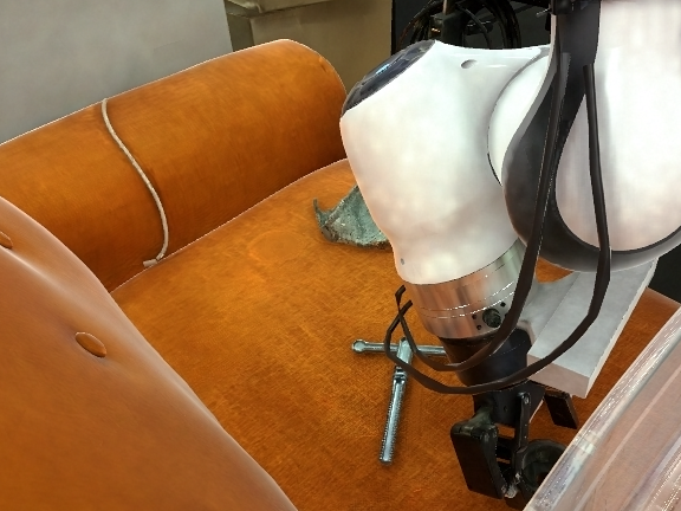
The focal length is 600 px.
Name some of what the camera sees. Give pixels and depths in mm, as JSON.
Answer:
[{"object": "white cable", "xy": [135, 165], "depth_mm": 788}]

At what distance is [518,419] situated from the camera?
44.0 centimetres

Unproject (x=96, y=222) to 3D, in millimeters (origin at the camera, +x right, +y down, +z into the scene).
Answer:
(-306, -40, 763)

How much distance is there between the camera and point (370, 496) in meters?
0.52

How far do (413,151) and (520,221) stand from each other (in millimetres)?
84

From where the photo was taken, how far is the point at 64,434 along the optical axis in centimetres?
26.7

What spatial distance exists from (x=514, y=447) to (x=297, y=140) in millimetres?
623

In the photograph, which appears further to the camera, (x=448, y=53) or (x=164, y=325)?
(x=164, y=325)

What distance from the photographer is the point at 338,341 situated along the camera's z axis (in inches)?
26.24

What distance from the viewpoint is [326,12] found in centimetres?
172.9

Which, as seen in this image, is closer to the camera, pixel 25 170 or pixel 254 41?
pixel 25 170

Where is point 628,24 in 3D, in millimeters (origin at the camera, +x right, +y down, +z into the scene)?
(118, -94, 250)

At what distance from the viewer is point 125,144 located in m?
0.80

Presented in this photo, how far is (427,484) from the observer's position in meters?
0.52

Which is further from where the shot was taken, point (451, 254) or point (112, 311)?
point (112, 311)

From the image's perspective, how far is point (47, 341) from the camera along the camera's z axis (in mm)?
341

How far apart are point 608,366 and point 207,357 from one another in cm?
42.4

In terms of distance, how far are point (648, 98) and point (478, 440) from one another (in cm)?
25.1
